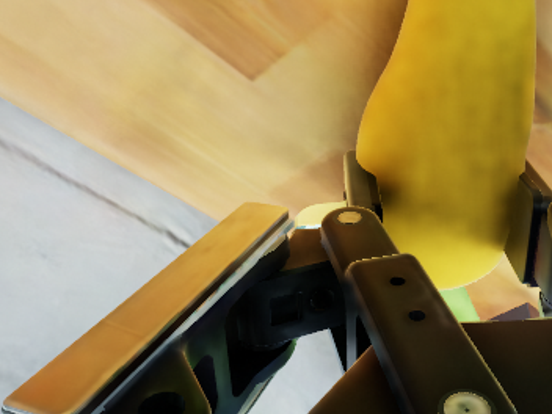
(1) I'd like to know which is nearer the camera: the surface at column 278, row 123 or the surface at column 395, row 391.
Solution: The surface at column 395, row 391.
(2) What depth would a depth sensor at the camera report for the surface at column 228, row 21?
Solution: Around 0.146 m.
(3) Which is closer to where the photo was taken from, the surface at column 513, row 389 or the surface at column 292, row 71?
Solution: The surface at column 513, row 389.
